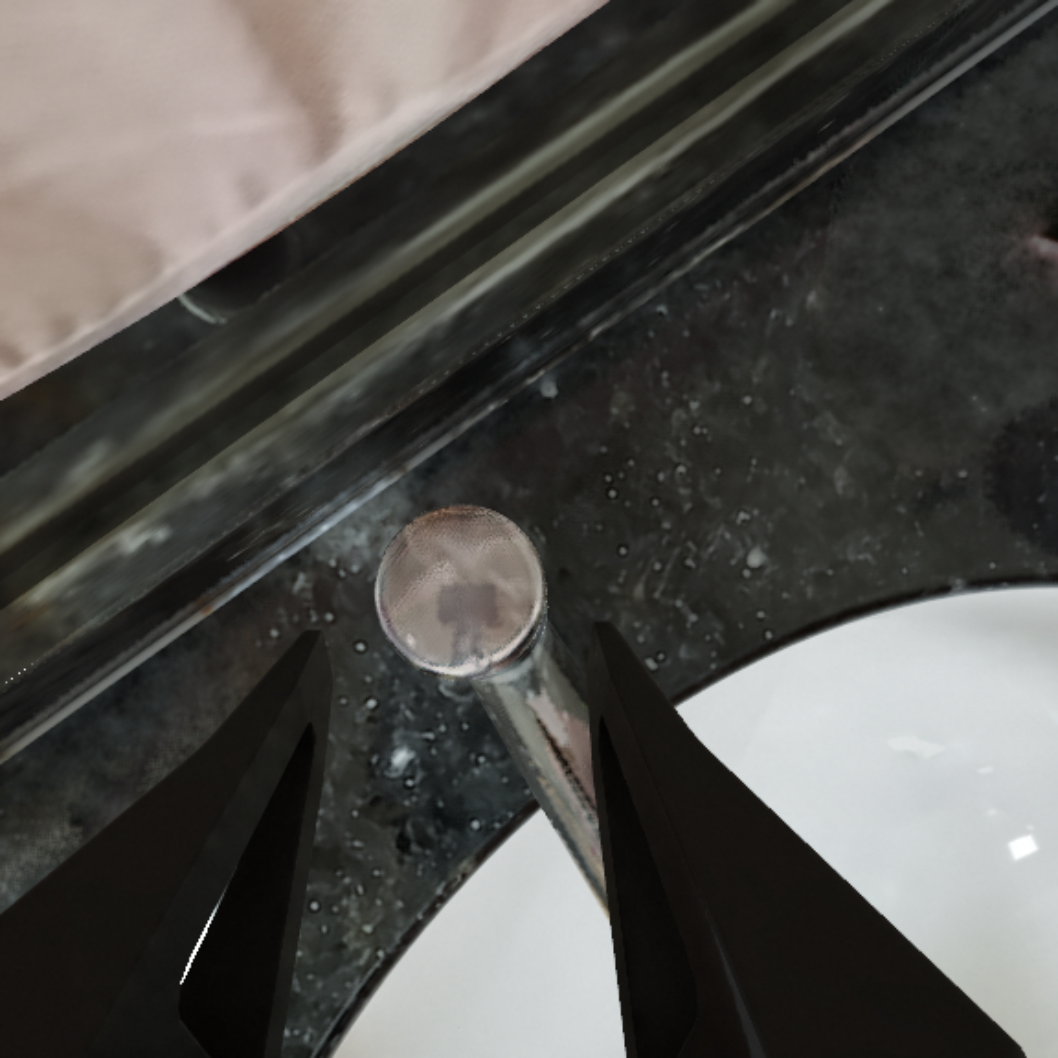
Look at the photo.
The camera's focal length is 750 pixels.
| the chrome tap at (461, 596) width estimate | 1.2in |
